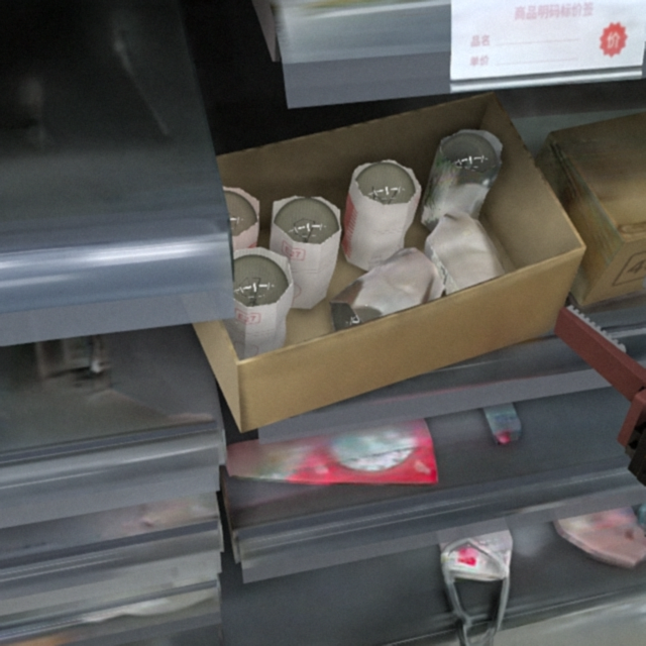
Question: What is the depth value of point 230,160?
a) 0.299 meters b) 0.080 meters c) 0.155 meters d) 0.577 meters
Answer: d

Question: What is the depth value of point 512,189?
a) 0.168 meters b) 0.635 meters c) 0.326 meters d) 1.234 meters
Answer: b

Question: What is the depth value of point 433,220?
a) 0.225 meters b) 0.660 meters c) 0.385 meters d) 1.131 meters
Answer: b

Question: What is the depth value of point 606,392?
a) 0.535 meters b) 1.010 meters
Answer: b

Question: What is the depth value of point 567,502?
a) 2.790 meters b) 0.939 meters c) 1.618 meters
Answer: b

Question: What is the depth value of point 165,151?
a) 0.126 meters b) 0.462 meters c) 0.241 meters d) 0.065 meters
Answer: b

